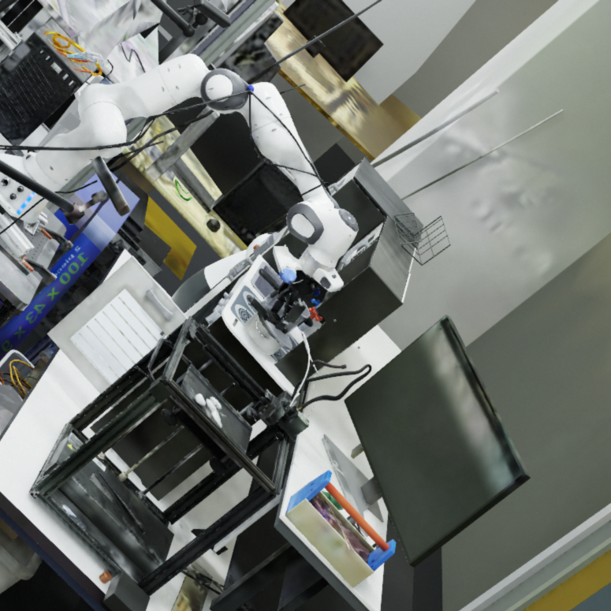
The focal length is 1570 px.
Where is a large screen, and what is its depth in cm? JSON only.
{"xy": [427, 467], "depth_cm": 401.7}
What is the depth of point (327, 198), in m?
4.113
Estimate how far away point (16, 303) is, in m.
4.028
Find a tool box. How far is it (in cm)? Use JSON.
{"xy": [307, 509], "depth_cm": 368.6}
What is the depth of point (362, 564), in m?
3.710
